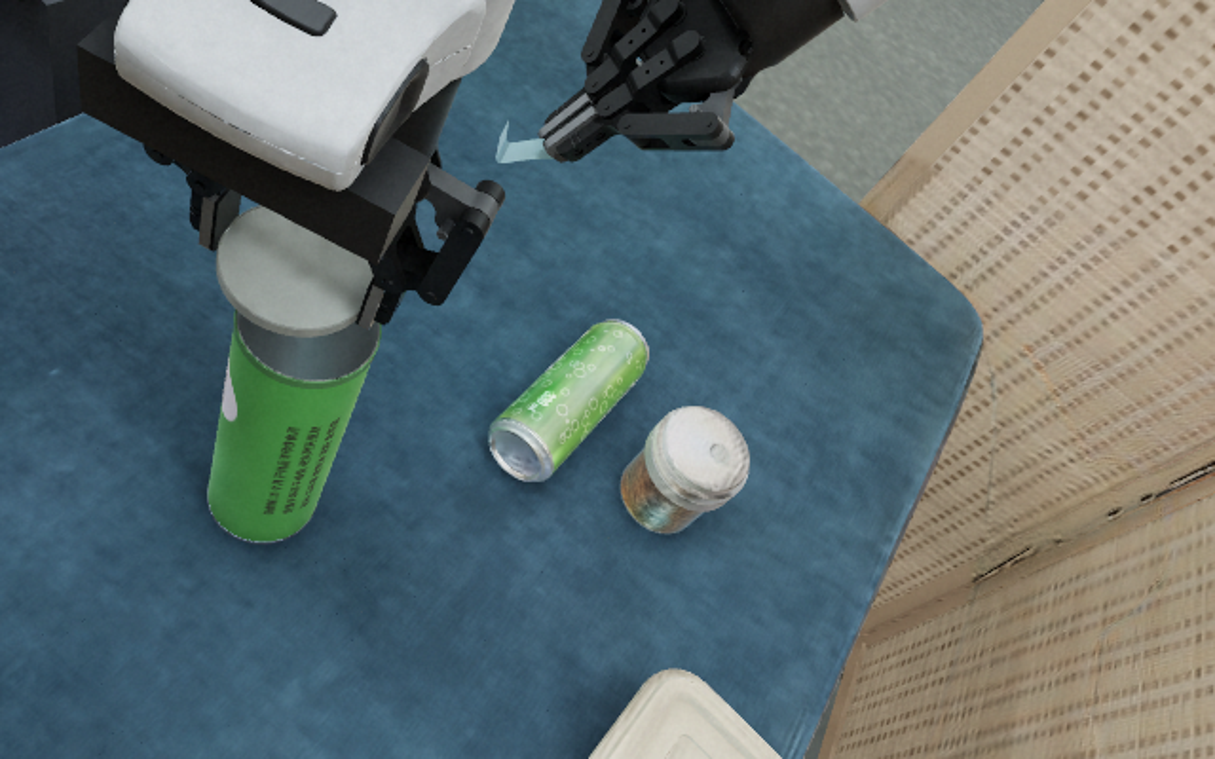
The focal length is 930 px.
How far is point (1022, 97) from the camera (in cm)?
92.1
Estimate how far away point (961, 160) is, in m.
0.99
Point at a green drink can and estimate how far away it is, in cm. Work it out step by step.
Position in the image: (583, 403)
Endpoints: (503, 467), (638, 332)
Size in the image = √((638 - 503)² + (467 - 332)²) = 191 px
True size ≈ 15.1 cm
Depth = focal length × true size / size in the image = 930 × 15.1 / 191 = 73.5 cm
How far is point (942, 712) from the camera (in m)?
1.23
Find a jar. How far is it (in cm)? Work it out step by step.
Position in the image: (636, 477)
Endpoints: (626, 468), (681, 531)
Size in the image = √((681 - 626)² + (531 - 468)²) = 84 px
True size ≈ 6.2 cm
Depth = focal length × true size / size in the image = 930 × 6.2 / 84 = 68.6 cm
